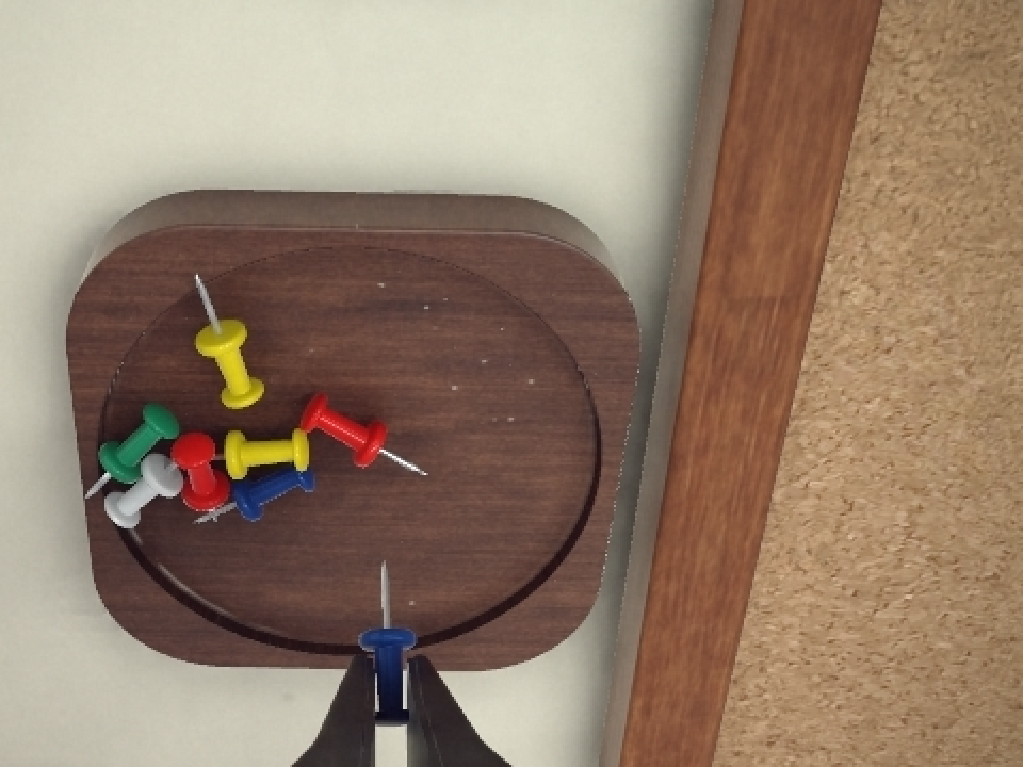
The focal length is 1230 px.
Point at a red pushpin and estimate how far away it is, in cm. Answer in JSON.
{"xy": [316, 414], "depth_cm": 19.3}
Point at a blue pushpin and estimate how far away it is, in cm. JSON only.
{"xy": [384, 670], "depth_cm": 17.0}
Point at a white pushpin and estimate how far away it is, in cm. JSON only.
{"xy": [122, 503], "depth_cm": 20.5}
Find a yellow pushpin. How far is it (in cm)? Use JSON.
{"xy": [226, 346], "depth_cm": 18.5}
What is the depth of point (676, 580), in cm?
21.2
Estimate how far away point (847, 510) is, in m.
0.21
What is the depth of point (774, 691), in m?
0.23
